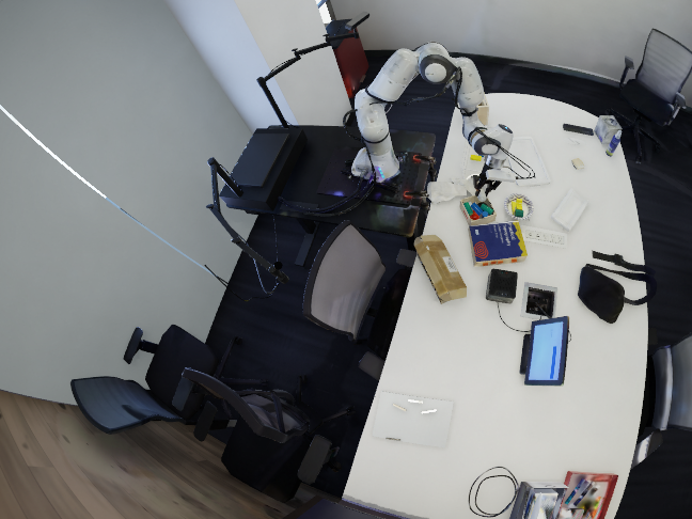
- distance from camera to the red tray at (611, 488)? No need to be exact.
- 0.8 m
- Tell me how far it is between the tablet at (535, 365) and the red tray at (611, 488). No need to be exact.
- 0.7 m
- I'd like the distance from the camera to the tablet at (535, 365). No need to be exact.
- 1.0 m
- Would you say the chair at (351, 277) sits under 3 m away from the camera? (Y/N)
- Y
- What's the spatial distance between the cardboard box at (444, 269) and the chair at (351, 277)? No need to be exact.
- 0.4 m
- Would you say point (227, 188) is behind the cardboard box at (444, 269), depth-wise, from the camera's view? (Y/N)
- Y
